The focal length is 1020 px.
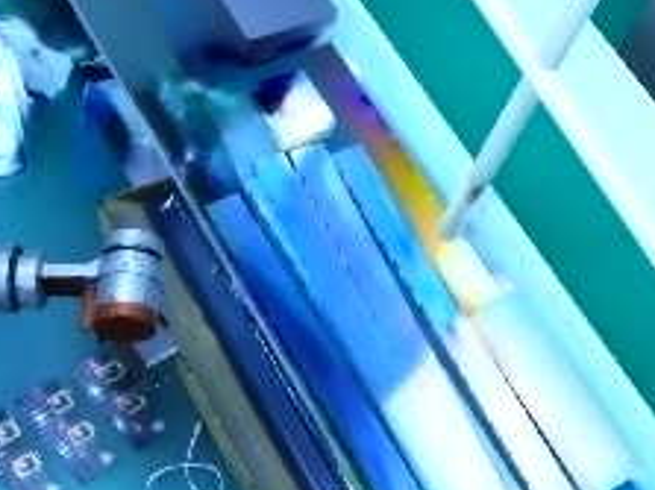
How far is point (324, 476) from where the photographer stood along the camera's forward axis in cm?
139.3

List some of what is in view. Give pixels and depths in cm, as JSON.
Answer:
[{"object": "long flat shiny strip", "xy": [439, 400], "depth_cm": 117.2}]

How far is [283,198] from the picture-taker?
127.1cm

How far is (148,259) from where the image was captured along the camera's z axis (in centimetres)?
107.7

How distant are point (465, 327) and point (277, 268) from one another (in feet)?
0.789

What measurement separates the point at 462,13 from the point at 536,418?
2.107 ft

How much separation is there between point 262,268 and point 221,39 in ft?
1.177

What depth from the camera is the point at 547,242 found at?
1.344m

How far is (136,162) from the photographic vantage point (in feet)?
5.341

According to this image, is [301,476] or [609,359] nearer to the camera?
[609,359]

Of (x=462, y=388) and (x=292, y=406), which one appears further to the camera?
(x=292, y=406)

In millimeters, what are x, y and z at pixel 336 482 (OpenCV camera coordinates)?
(13, 328, 1392)

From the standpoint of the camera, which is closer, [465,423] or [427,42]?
[465,423]

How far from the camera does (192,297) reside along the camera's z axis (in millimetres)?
1495

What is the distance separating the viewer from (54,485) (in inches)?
53.24

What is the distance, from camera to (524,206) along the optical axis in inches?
53.76

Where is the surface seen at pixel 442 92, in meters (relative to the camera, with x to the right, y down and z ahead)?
(0.163, -0.214, 1.437)

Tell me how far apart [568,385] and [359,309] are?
0.267 m
